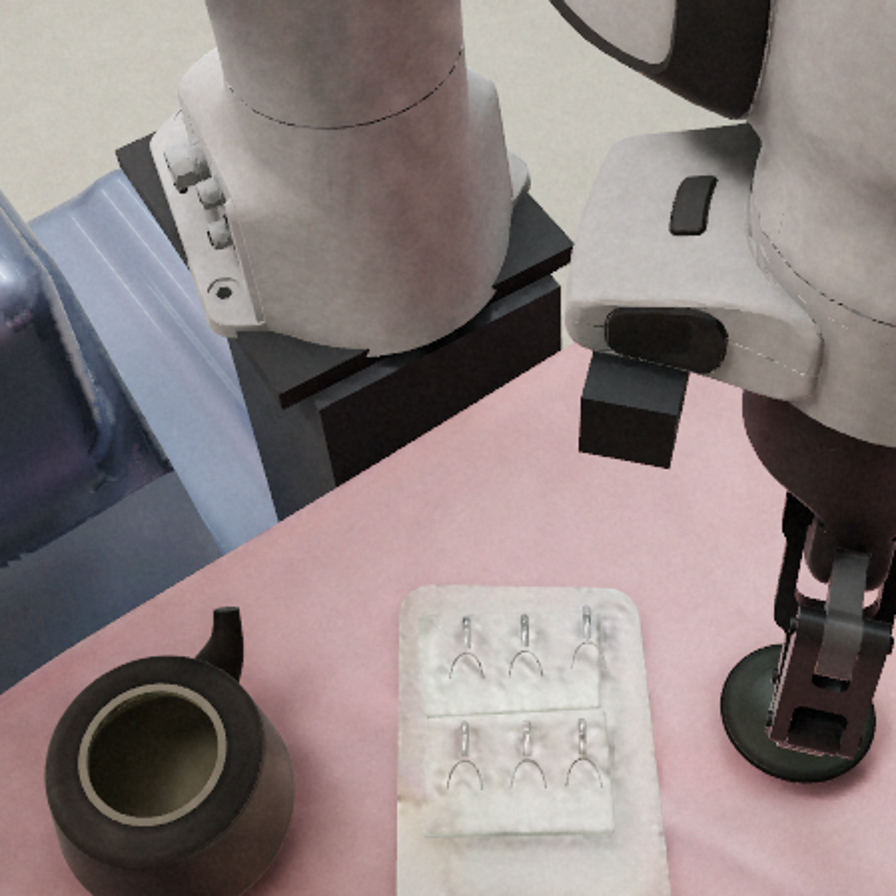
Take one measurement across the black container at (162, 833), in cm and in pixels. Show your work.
Physical size ≈ 9.3 cm
Edges: (52, 815), (280, 737)
Apparent size = √((280 − 52)² + (815 − 737)²) = 241 px
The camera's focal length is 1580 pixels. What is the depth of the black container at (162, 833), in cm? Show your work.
Depth = focal length × physical size / apparent size = 1580 × 9.3 / 241 = 61.0 cm
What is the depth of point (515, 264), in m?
0.796
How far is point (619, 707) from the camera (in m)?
0.654
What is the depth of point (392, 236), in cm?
73.2
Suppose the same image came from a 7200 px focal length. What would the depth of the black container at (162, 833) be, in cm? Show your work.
Depth = focal length × physical size / apparent size = 7200 × 9.3 / 241 = 277.8 cm
